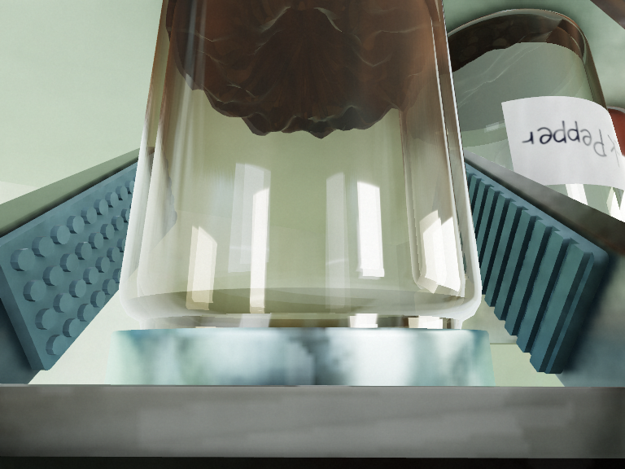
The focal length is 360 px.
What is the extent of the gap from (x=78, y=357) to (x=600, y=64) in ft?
1.15

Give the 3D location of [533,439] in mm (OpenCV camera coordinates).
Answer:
(14, 13, 22)

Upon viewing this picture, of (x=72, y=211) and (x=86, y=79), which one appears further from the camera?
(x=86, y=79)

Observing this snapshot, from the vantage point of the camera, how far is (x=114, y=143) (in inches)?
8.39

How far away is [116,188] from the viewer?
75 mm

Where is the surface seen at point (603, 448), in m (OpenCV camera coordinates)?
(0.017, 0.013, 0.021)

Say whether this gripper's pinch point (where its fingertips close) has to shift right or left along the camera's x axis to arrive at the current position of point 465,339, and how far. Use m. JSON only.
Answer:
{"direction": "right", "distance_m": 0.025}

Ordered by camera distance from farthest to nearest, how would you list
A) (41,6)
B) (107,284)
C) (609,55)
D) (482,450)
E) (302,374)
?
1. (609,55)
2. (41,6)
3. (107,284)
4. (302,374)
5. (482,450)

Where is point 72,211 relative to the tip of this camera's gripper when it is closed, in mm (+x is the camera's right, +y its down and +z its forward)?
(-39, 13, -52)

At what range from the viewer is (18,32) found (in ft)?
0.45

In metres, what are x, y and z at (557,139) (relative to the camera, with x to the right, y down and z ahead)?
(0.073, -0.028, 0.107)

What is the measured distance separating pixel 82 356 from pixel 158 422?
0.960ft

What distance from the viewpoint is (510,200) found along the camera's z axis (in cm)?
6.7

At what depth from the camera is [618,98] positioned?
0.570ft

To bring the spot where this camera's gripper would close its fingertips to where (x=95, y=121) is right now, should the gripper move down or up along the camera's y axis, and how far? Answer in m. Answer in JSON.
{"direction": "up", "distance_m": 0.044}

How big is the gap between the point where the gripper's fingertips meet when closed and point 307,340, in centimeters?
7.5

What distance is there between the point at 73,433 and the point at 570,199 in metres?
0.08

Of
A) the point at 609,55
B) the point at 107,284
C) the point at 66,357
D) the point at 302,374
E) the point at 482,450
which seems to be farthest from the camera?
the point at 66,357

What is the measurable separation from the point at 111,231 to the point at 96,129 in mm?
162

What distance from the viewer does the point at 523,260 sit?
0.205 feet

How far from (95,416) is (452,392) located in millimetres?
24

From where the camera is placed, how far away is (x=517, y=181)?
2.88 inches

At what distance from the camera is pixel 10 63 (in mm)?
152

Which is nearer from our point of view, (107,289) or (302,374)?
(302,374)

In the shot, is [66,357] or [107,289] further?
[66,357]

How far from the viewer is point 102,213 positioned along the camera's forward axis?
68 mm
